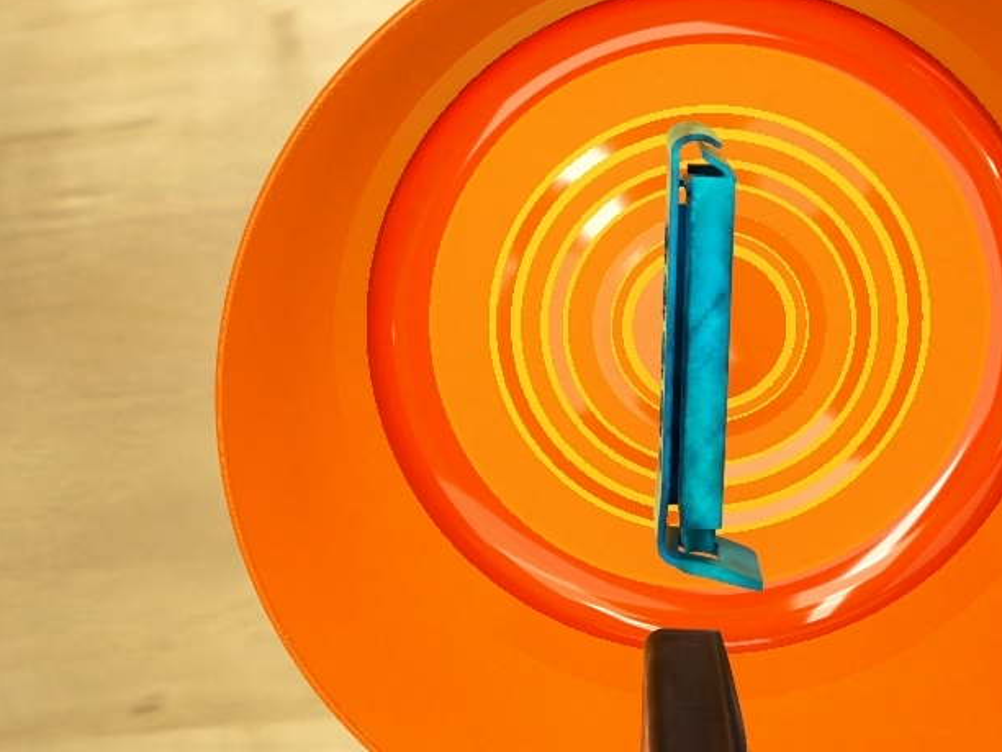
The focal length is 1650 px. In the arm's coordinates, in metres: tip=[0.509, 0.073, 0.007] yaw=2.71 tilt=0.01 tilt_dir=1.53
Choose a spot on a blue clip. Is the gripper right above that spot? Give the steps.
Blue clip: at (691, 243)
Spot straight below the gripper: (805, 463)
Error right in the picture: about -0.018 m
Error up in the picture: about 0.035 m
Picture right, in the arm's axes = (cos(yaw), sin(yaw)) = (cos(2.71), sin(2.71)) = (-0.908, 0.418)
Picture up, in the arm's axes = (-sin(yaw), cos(yaw)) = (-0.418, -0.908)
Move = error right * picture right + error up * picture up = -0.018 * (-0.908, 0.418) + 0.035 * (-0.418, -0.908) = (0.002, -0.039) m
New position = tip + move = (0.509, 0.073) + (0.002, -0.039) = (0.511, 0.034) m
Length of the move = sqrt(0.002^2 + (-0.039)^2) = 0.039 m
Lined up (within 0.02 m)? 0.039 >= 0.02, so no
